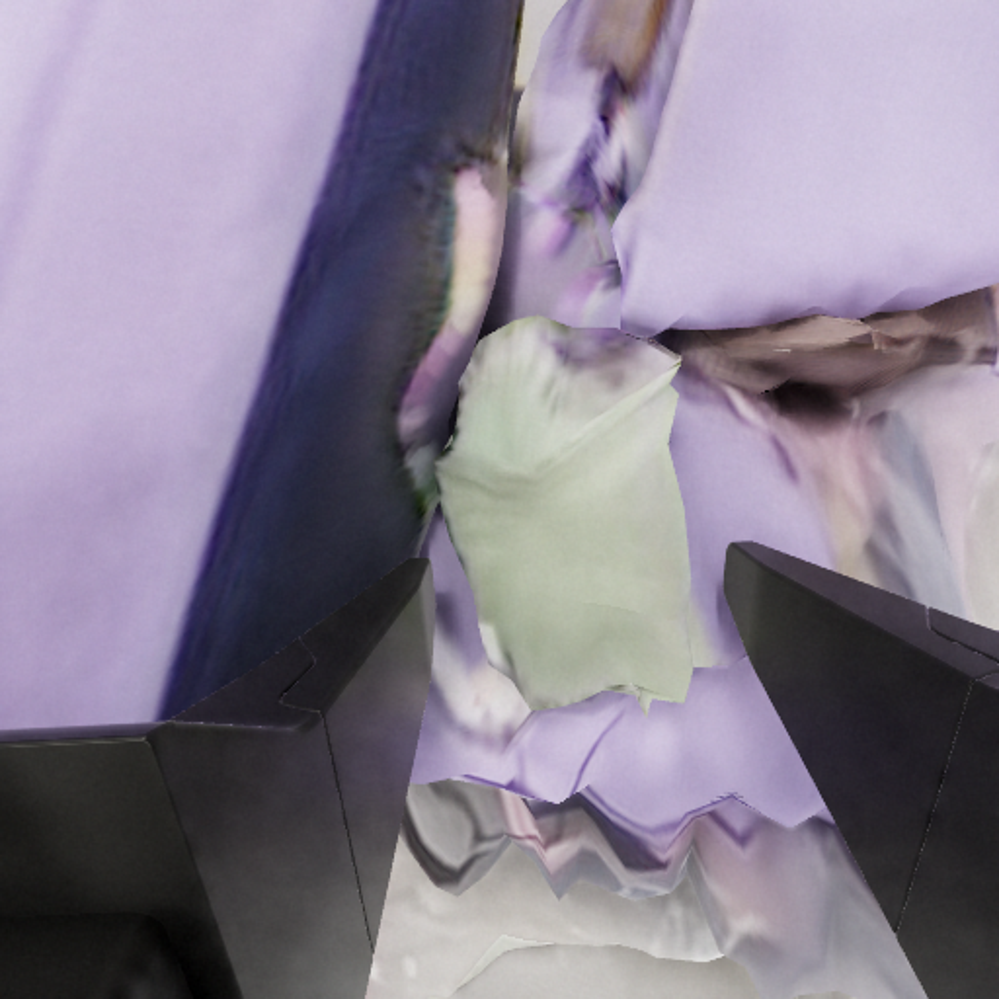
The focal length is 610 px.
Are my fingertips within 200 millimeters of the surface at (818, 30)? Write 1 for yes and 0 for no.
Answer: 1
Tell me the gap between the fingertips and the surface at (697, 207).
Answer: 78 millimeters
how far is the hand from the surface at (724, 246) at the finger tips
Answer: 71 millimeters
